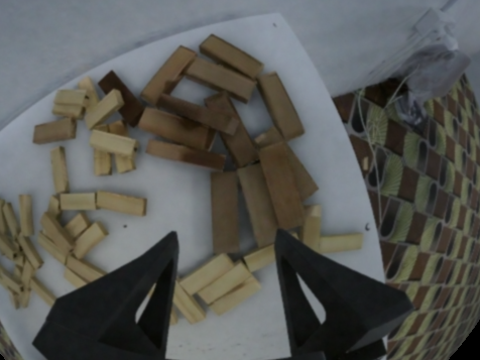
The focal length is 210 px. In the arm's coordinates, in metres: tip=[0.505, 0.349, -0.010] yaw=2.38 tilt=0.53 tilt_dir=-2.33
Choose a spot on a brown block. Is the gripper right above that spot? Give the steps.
Brown block: at (219, 203)
Spot straight below the gripper: (225, 223)
Gap right in the image ≈ -0.005 m
Gap up in the image ≈ 0.017 m
Image right, in the arm's axes = (cos(yaw), sin(yaw)) = (cos(2.38), sin(2.38)) = (-0.724, 0.690)
Image up, in the arm's axes = (-sin(yaw), cos(yaw)) = (-0.690, -0.724)
Move = gap right × image right + gap up × image up = -0.005 × (-0.724, 0.690) + 0.017 × (-0.690, -0.724) = (-0.008, -0.016) m
Target = tip + move = (0.505, 0.349) + (-0.008, -0.016) = (0.497, 0.333) m
Length of the move = √((-0.008)² + (-0.016)²) = 0.018 m
Lined up (within 0.02 m)? 0.018 < 0.02, so yes
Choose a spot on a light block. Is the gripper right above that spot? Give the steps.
Light block: at (114, 102)
Spot straight below the gripper: (225, 223)
Gap right in the image ≈ -0.105 m
Gap up in the image ≈ 0.106 m
Image right, in the arm's axes = (cos(yaw), sin(yaw)) = (cos(2.38), sin(2.38)) = (-0.724, 0.690)
Image up, in the arm's axes = (-sin(yaw), cos(yaw)) = (-0.690, -0.724)
Move = gap right × image right + gap up × image up = -0.105 × (-0.724, 0.690) + 0.106 × (-0.690, -0.724) = (0.003, -0.149) m
Target = tip + move = (0.505, 0.349) + (0.003, -0.149) = (0.508, 0.200) m
Length of the move = √(0.003² + (-0.149)²) = 0.149 m
Lined up (within 0.02 m)? 0.149 ≥ 0.02, so no
